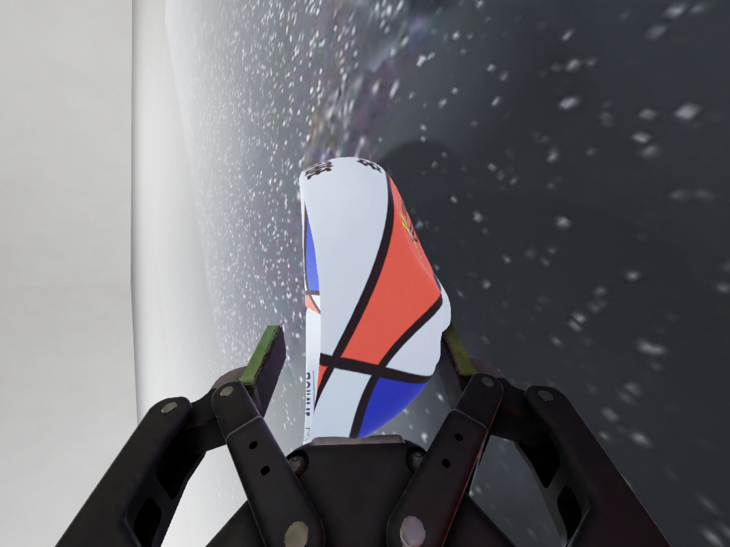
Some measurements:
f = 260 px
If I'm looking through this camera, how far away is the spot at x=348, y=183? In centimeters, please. about 10.9 cm
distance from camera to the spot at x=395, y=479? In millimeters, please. about 74 mm
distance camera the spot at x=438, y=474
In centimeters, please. about 6.9 cm
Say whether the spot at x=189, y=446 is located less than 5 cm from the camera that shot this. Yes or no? no
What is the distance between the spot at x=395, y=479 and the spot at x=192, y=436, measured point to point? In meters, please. about 0.075 m
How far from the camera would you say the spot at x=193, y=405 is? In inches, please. about 4.0 in
